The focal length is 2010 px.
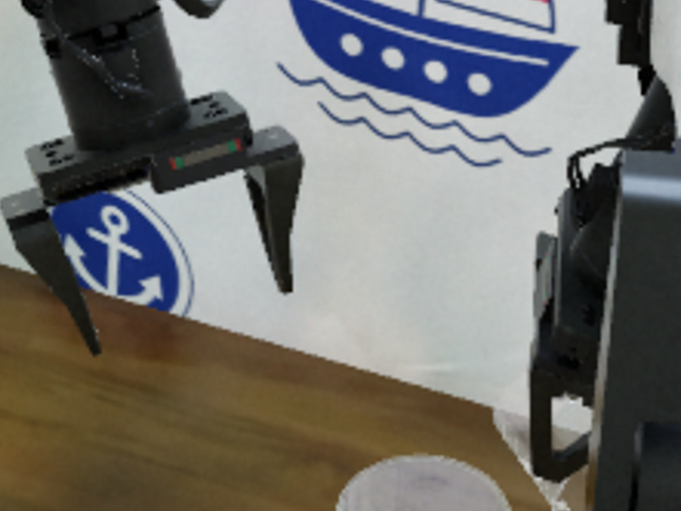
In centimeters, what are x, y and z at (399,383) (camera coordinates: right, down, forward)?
(3.7, 8.2, 128.4)

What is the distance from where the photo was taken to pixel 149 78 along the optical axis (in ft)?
3.090

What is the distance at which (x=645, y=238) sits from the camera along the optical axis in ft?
1.802

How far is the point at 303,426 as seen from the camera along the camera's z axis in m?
1.244

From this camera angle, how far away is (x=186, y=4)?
37.82 inches

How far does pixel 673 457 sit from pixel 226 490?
658 millimetres

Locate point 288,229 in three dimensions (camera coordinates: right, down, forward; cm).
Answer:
(-2.5, -1.3, 98.0)

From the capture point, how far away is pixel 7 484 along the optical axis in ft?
3.906

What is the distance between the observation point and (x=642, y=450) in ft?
1.830

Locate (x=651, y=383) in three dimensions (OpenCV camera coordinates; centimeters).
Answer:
(8.6, 3.5, 55.3)

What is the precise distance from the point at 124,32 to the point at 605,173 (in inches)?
9.65

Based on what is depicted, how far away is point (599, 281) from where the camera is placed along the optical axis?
0.830 metres

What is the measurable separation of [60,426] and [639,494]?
729 mm

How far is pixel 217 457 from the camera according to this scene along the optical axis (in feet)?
3.991

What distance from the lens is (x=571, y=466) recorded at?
0.880 m
